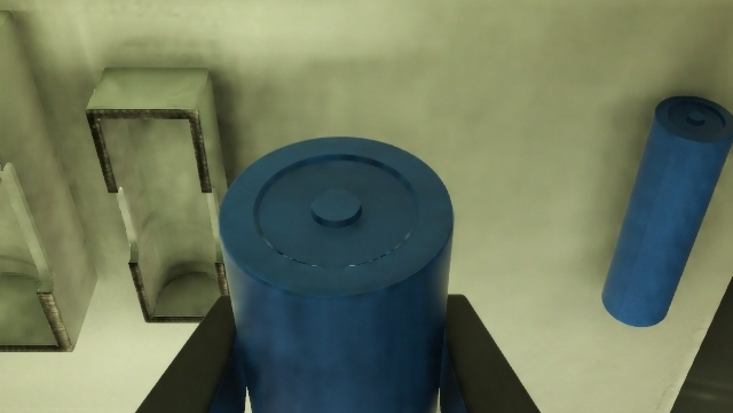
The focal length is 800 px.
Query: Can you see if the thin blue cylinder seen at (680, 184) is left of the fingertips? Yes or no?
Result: No.
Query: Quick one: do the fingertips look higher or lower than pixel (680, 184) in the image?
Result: Lower.
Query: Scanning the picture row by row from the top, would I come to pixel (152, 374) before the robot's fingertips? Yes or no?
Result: No.
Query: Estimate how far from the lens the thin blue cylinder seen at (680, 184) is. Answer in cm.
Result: 14.2 centimetres.
